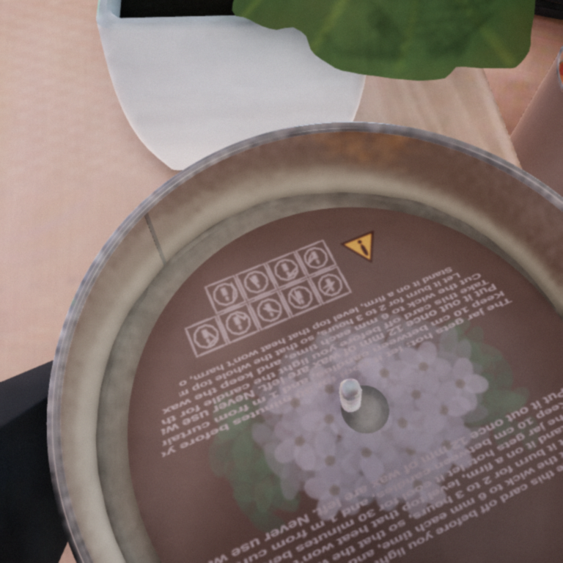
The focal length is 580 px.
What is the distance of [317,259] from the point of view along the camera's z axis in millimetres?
94

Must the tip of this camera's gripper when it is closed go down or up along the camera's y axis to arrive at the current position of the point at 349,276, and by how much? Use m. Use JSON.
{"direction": "up", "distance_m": 0.020}

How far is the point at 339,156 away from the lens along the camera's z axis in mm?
91

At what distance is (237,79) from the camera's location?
0.142 meters

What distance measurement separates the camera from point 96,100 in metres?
0.198

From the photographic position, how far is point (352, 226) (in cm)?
9.6

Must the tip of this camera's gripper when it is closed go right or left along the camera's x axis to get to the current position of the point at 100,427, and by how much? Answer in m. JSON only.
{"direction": "left", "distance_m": 0.036}

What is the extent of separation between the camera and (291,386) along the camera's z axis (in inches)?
3.34

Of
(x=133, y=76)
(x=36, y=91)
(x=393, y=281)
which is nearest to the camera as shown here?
(x=393, y=281)

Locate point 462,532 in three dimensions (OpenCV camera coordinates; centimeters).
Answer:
(2.4, 3.3, 7.7)

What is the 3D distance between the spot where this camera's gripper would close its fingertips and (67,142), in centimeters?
13.2

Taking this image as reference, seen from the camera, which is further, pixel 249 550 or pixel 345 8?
pixel 345 8

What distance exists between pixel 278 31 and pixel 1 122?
11.3cm

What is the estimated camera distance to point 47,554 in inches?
3.18

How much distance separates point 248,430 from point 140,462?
0.015m

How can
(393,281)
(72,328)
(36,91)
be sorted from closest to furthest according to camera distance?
(72,328) < (393,281) < (36,91)

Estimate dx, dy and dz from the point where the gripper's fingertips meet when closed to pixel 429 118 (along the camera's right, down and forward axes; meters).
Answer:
(0.040, -0.075, 0.088)

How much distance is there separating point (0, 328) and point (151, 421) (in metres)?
0.101

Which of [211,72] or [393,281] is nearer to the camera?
[393,281]

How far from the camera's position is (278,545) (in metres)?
0.076

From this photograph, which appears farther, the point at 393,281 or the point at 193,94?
the point at 193,94

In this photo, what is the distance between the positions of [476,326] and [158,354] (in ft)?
0.160

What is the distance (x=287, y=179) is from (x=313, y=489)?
4.8 cm

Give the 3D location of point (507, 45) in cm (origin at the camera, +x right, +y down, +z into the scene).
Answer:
(4.3, -4.4, 10.8)

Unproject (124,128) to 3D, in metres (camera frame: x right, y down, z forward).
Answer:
(-0.052, -0.051, 0.193)

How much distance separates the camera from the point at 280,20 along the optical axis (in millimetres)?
107

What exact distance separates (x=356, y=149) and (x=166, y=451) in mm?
53
